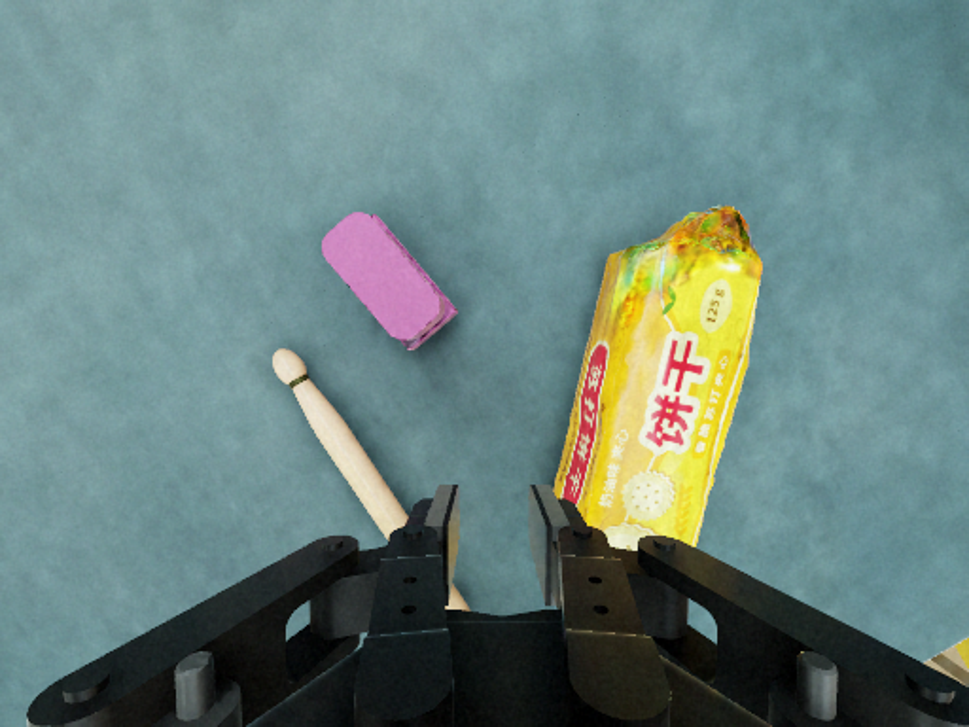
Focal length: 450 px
is the gripper right of the purple toy block at pixel (404, 283)
Yes
is the gripper right of the yellow biscuit pack at pixel (695, 319)
No
is the gripper right of the drumstick at pixel (320, 419)
Yes
is the gripper right of point (606, 478)
No
is the gripper right of point (833, 61)
No
What's the distance between the gripper's fingertips and point (506, 233) (metres)?
About 0.150 meters
In the approach direction, what's the distance between the fingertips and the yellow biscuit pack at pixel (695, 319) (metres)?
About 0.039 meters
In the gripper's frame of reference, is the drumstick at pixel (320, 419) up or down from the jaws' axis, and how much (metres)?
Up 0.019 meters
